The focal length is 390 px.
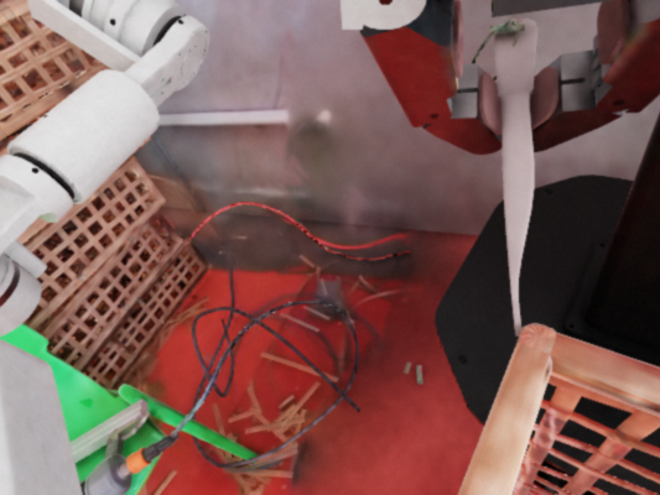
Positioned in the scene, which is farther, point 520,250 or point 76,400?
point 76,400

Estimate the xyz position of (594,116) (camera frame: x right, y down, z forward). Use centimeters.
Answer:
(13.4, -6.6, 19.8)

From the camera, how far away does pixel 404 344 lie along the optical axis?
34.91 inches

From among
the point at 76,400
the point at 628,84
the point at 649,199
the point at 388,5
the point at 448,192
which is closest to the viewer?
the point at 388,5

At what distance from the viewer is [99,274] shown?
87.1 centimetres

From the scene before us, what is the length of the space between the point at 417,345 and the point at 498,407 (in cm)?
73.3

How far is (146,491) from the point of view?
2.674 ft

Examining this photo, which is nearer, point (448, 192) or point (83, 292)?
point (83, 292)

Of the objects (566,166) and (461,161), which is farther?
(461,161)

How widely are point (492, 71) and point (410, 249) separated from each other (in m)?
0.488

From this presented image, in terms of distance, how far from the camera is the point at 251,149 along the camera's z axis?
1.101 meters

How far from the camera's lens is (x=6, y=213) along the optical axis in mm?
322

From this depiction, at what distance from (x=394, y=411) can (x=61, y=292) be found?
0.698 metres

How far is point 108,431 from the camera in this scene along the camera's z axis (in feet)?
1.977

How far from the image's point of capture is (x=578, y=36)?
622 mm

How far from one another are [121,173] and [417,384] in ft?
2.462

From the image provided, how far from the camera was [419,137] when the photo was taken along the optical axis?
87.4 centimetres

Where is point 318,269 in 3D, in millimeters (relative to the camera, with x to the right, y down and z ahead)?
(-30, 61, 1107)

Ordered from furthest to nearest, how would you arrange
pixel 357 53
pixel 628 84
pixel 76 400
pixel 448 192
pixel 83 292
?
pixel 448 192 > pixel 83 292 > pixel 357 53 > pixel 76 400 > pixel 628 84

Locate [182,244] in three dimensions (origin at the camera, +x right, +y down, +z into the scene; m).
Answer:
(-0.410, -0.009, 1.097)

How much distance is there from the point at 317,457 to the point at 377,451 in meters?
0.119

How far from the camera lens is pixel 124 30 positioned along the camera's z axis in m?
0.422

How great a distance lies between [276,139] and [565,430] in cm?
86.9
